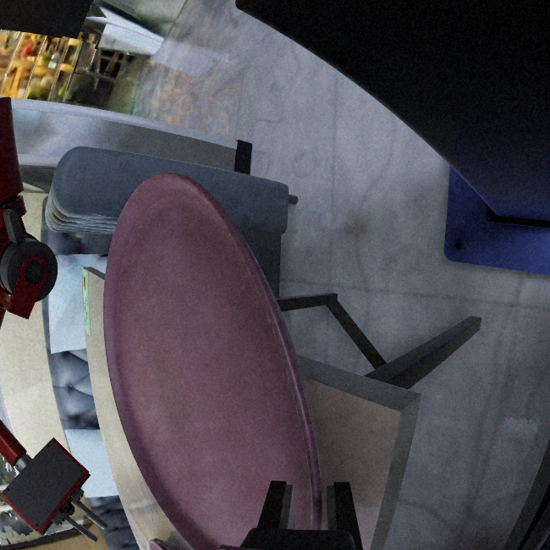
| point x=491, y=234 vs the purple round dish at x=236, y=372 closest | the purple round dish at x=236, y=372 |
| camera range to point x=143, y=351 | 29.5 cm |
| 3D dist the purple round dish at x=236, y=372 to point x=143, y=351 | 16.4 cm |
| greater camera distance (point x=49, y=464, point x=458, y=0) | point x=49, y=464 |
